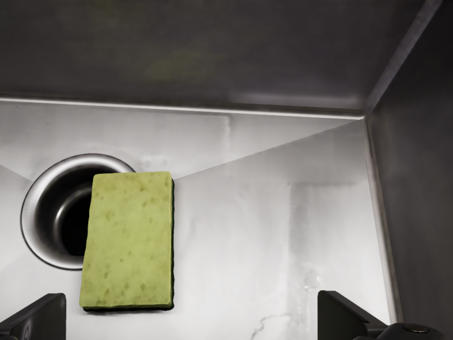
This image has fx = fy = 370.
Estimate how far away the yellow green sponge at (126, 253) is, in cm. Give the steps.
Actual size ≈ 11.6 cm
Edges: (126, 172), (126, 310)
Apparent size = 310 - 172 = 138 px
Depth = focal length · actual size / apparent size = 370 · 11.6 / 138 = 31.1 cm
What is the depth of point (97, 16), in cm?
28.8
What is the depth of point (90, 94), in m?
0.371
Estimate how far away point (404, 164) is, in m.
0.288
